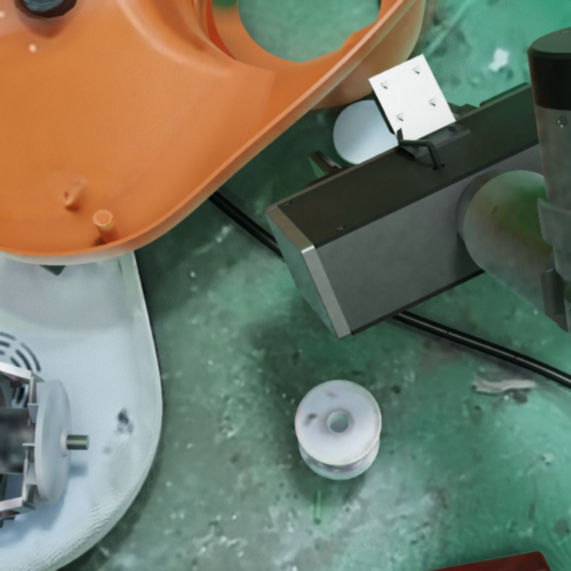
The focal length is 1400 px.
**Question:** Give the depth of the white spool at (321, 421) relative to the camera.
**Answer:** 67.0 cm

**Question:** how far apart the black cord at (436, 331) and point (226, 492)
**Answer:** 13.8 cm

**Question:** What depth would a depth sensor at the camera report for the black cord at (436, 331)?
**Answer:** 73.1 cm

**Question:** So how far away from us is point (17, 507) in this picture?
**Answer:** 66.4 cm

